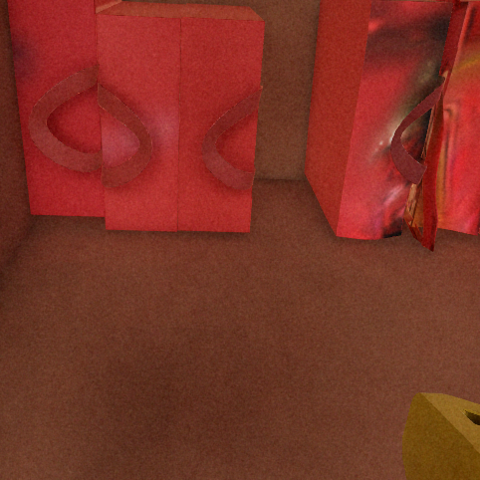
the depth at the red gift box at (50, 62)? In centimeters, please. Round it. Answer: 39 centimetres
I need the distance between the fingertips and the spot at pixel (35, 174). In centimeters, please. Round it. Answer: 36 centimetres
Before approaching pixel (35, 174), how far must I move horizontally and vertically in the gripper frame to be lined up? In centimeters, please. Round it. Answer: left 13 centimetres, down 9 centimetres
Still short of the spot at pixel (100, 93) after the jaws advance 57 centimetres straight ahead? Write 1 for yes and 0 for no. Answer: 0
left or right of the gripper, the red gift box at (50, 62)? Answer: left
